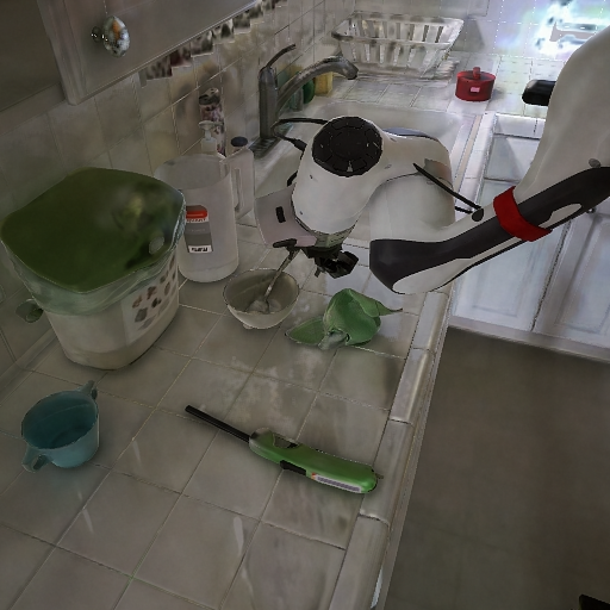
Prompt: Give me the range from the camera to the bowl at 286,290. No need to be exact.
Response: 0.98 m.

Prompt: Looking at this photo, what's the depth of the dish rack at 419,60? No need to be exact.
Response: 1.83 m.

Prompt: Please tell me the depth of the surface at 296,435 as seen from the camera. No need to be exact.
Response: 0.79 m.

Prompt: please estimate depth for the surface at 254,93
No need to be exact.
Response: 1.50 m.

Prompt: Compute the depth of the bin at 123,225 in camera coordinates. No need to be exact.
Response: 0.81 m.

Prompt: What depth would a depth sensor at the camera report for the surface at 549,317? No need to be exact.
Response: 2.04 m.

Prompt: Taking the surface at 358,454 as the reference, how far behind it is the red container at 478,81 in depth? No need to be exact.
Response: 0.95 m.

